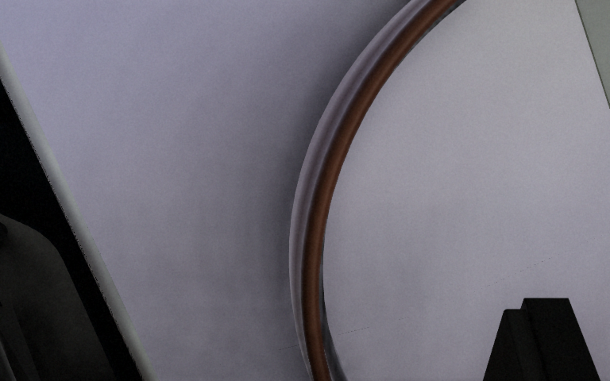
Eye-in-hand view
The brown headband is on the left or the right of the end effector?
Right

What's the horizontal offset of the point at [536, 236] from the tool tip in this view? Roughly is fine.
Right 2 in

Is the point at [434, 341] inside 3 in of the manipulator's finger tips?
Yes

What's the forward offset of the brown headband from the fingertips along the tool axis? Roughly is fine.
About 1 in

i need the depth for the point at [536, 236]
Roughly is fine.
About 6 in

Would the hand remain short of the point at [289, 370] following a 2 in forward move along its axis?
No

